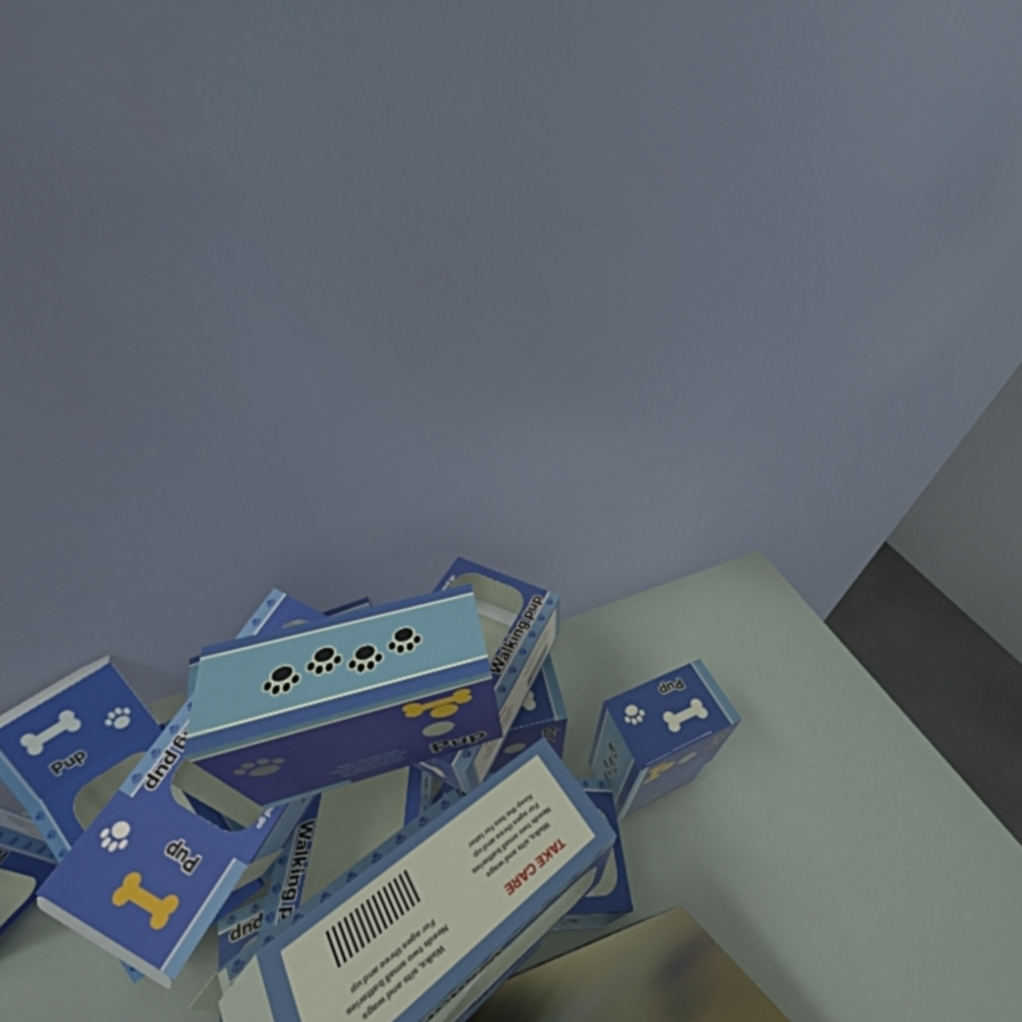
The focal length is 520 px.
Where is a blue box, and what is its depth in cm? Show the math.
Pixel: (169, 878)
Edges: (112, 796), (232, 891)
Apparent span = sqrt((232 - 112)^2 + (891 - 796)^2) = 153 px
Real span: about 11.6 cm
Distance = focal length * real span / apparent span = 520 * 11.6 / 153 = 39.4 cm
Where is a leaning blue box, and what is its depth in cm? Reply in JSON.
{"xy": [275, 720], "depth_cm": 30.4}
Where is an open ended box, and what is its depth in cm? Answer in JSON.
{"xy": [339, 978], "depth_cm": 24.8}
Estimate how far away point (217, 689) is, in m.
0.32
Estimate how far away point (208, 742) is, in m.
0.29
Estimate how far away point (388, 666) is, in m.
0.33
